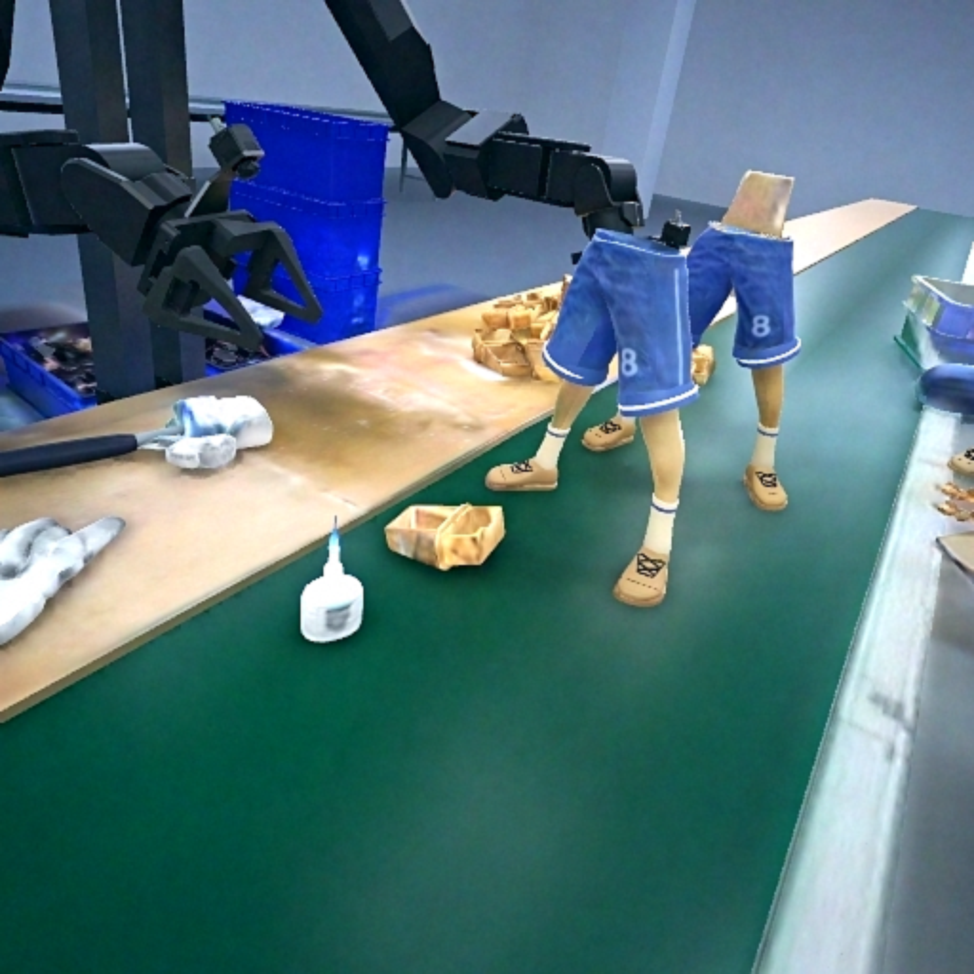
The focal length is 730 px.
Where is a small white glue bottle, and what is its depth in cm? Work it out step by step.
Pixel: (328, 621)
Opposite edges: (300, 596), (363, 596)
Span in pixels = 363 − 300 = 63 px
Physical span ≈ 4.2 cm
Depth = focal length × physical span ÷ span in pixels = 730 × 4.2 ÷ 63 = 48.7 cm
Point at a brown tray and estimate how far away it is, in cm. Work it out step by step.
Pixel: (438, 539)
Opposite edges: (386, 539), (503, 535)
Span in pixels = √((503 − 386)² + (539 − 535)²) = 117 px
Physical span ≈ 9.7 cm
Depth = focal length × physical span ÷ span in pixels = 730 × 9.7 ÷ 117 = 60.5 cm
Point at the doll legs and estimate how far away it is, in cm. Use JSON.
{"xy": [623, 269], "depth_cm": 54.0}
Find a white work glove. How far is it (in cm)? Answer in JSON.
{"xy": [37, 552], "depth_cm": 50.6}
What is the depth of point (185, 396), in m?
0.803
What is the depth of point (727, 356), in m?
1.257
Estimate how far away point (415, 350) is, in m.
1.036
